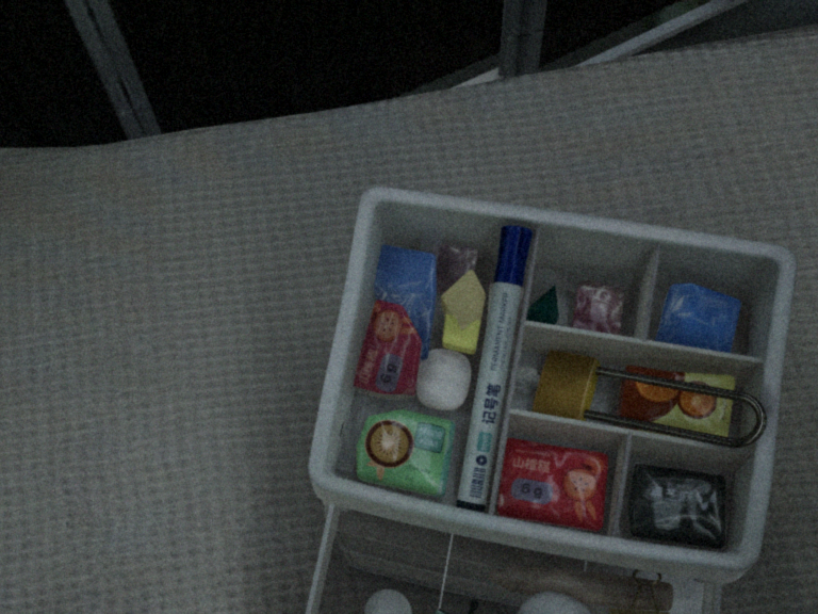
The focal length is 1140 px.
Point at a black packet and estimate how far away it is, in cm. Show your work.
Pixel: (680, 503)
Endpoints: (628, 499), (725, 513)
Apparent size = sqrt((725 - 628)^2 + (513 - 499)^2) = 98 px
Actual size ≈ 4.5 cm
Distance from the camera = focal length * actual size / apparent size = 1140 * 4.5 / 98 = 52.3 cm
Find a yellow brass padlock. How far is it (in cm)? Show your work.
Pixel: (571, 393)
Endpoints: (636, 428), (646, 375)
Apparent size = sqrt((646 - 636)^2 + (428 - 375)^2) = 54 px
Actual size ≈ 2.7 cm
Distance from the camera = focal length * actual size / apparent size = 1140 * 2.7 / 54 = 57.0 cm
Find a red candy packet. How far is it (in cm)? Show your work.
Pixel: (552, 481)
Endpoints: (548, 523), (560, 446)
Apparent size = sqrt((560 - 548)^2 + (523 - 446)^2) = 78 px
Actual size ≈ 3.8 cm
Distance from the camera = focal length * actual size / apparent size = 1140 * 3.8 / 78 = 55.5 cm
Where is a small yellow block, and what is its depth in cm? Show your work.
Pixel: (462, 311)
Endpoints: (454, 350), (467, 270)
Apparent size = sqrt((467 - 454)^2 + (350 - 270)^2) = 81 px
Actual size ≈ 4.2 cm
Distance from the camera = focal length * actual size / apparent size = 1140 * 4.2 / 81 = 59.1 cm
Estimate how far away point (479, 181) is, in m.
0.852
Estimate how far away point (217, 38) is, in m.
1.310
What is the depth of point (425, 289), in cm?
59.4
